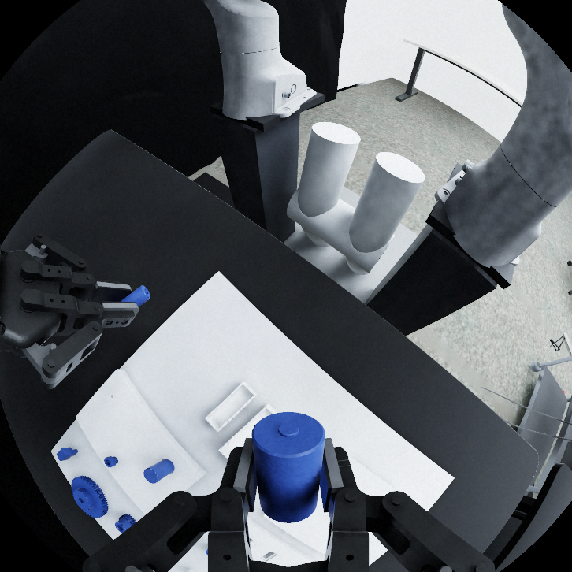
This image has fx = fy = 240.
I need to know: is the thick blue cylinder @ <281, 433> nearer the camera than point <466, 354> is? yes
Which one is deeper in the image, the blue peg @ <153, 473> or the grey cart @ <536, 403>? the grey cart
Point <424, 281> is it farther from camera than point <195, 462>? yes
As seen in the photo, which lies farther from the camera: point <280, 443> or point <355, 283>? point <355, 283>
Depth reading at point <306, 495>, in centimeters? 8.5 cm
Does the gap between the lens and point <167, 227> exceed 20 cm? yes
